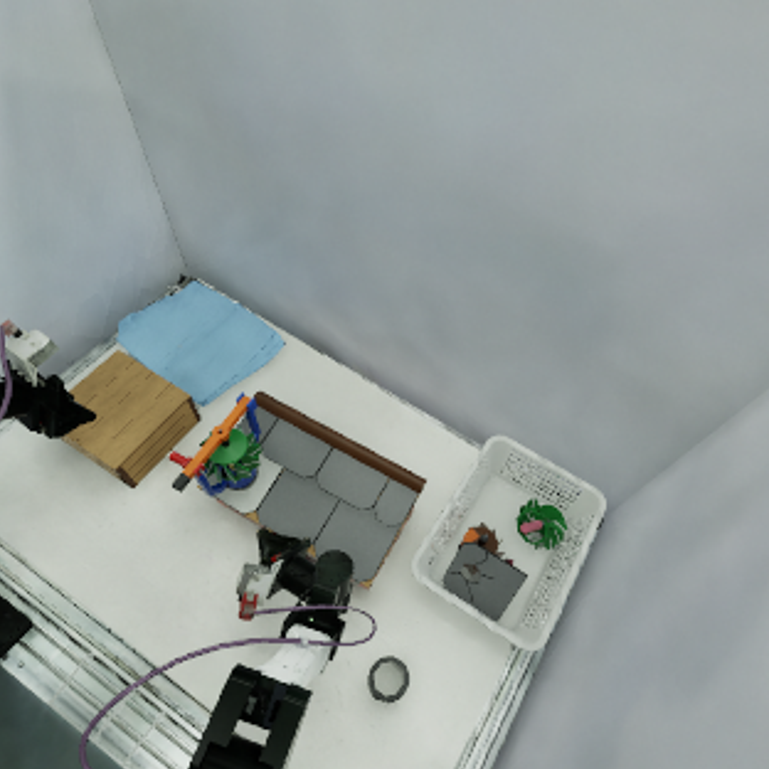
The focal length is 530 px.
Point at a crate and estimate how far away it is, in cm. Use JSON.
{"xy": [126, 407], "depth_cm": 106.8}
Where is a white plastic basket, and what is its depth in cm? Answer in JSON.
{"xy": [481, 504], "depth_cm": 113.9}
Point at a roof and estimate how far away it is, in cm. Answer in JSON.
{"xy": [388, 486], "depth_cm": 98.0}
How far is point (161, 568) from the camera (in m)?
1.017
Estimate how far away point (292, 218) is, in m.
1.046
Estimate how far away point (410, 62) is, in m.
0.684
